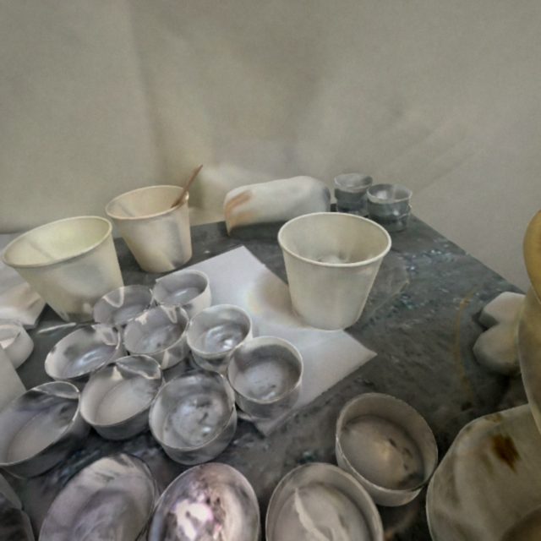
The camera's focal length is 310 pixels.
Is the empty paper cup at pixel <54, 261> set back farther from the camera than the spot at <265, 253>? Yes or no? No.
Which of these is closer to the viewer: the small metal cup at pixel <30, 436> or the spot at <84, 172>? small metal cup at pixel <30, 436>
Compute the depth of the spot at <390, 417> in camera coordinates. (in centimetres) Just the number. 15.5
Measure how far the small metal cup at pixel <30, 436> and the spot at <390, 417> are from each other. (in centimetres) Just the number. 18.8
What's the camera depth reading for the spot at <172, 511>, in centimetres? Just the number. 12.8
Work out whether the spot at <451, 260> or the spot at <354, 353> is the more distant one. spot at <451, 260>
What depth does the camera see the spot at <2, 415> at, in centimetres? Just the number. 15.6
